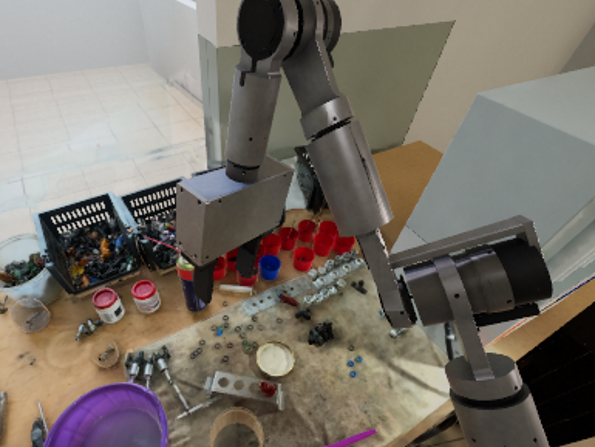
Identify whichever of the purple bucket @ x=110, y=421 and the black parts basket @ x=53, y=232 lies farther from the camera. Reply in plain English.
The black parts basket is further away.
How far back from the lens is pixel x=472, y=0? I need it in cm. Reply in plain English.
It's 129.2 cm away.
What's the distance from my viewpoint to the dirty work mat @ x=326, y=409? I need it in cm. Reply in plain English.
Somewhere near 59.1 cm.
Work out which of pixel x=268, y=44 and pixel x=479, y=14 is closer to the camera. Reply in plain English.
Pixel x=268, y=44 sits closer.
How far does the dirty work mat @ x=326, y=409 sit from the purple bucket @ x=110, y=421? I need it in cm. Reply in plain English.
They're about 40.0 cm apart.
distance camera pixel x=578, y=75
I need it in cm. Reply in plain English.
Around 68.6 cm.
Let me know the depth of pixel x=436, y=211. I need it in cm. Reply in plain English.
Somewhere near 67.1 cm.
